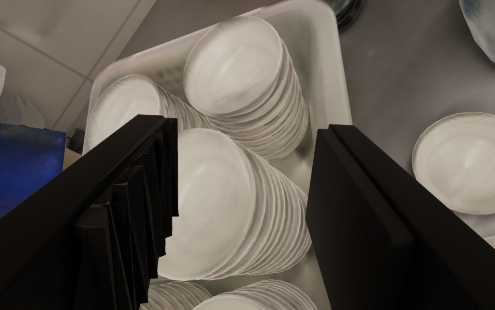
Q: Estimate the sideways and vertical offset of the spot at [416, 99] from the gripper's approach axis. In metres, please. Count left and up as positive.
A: [-0.149, -0.024]
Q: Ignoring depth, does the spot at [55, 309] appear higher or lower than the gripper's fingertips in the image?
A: lower
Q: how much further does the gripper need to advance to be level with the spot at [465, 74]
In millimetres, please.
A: 199
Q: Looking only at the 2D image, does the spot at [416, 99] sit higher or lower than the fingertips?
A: higher
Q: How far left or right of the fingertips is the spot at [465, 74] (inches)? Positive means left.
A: -7.2
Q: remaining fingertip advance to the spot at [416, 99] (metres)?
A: 0.202
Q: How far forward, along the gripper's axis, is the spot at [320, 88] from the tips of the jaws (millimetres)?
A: 145
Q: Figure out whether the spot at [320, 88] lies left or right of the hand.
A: right
